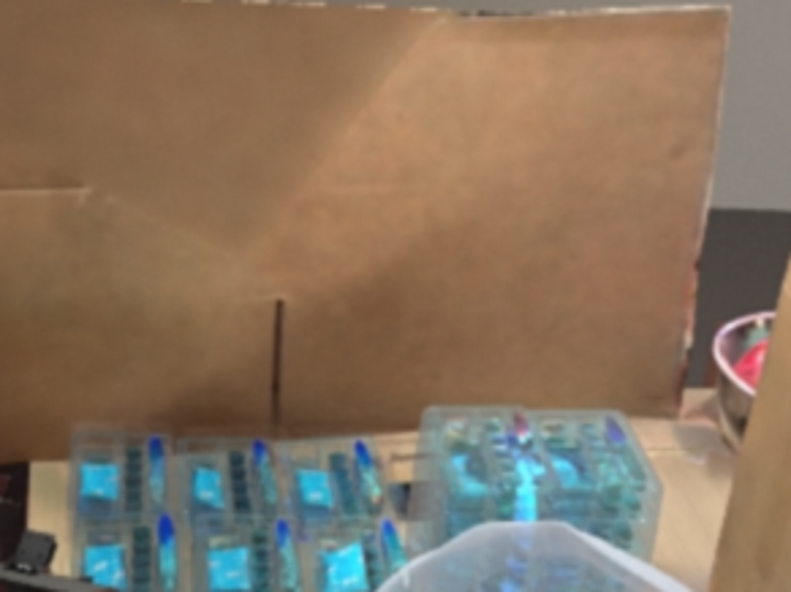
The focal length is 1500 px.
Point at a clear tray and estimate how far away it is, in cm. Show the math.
Position in the image: (226, 460)
Edges: (176, 479), (279, 473)
Apparent size = sqrt((279 - 176)^2 + (479 - 473)^2) = 103 px
True size: about 11.3 cm
Depth = focal length * true size / apparent size = 1500 * 11.3 / 103 = 164.6 cm
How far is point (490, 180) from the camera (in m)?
1.686
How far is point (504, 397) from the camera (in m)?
1.886
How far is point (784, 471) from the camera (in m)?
1.437
